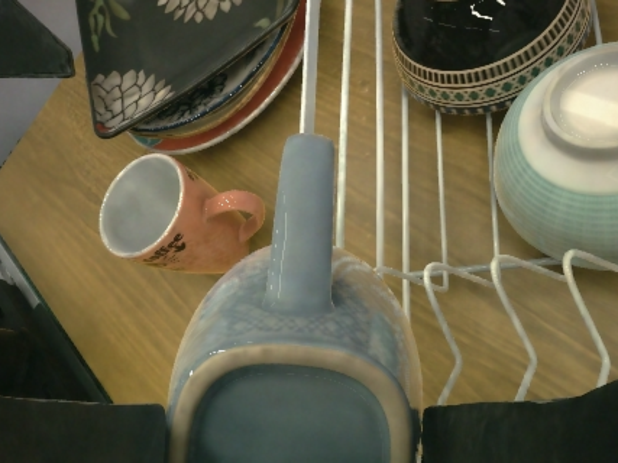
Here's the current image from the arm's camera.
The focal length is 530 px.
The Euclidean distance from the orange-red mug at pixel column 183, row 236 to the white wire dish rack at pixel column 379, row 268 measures 134 millimetres.
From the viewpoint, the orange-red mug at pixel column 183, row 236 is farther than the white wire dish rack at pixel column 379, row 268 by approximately 79 millimetres.
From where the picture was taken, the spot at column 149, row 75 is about 433 millimetres away.
